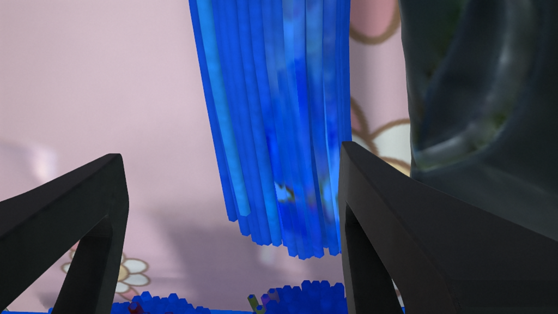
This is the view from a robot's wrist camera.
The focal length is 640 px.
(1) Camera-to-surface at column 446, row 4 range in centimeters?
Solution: Around 20.3 centimeters.
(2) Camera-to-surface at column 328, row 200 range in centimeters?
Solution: Around 26.5 centimeters.
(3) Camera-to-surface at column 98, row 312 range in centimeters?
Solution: Around 12.0 centimeters.
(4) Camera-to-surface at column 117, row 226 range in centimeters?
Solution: Around 13.1 centimeters.
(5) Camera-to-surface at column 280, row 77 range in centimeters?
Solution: Around 20.8 centimeters.
